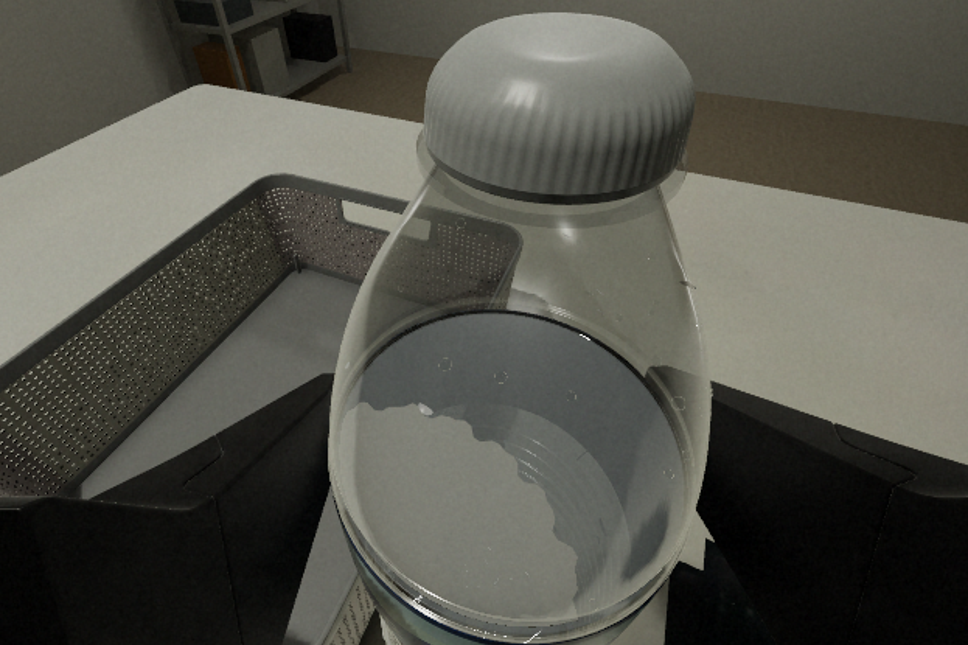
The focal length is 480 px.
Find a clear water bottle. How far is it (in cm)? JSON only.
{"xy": [519, 468], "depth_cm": 5.1}
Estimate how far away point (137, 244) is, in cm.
63.8
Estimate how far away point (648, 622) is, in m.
0.31
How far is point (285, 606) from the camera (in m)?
0.07
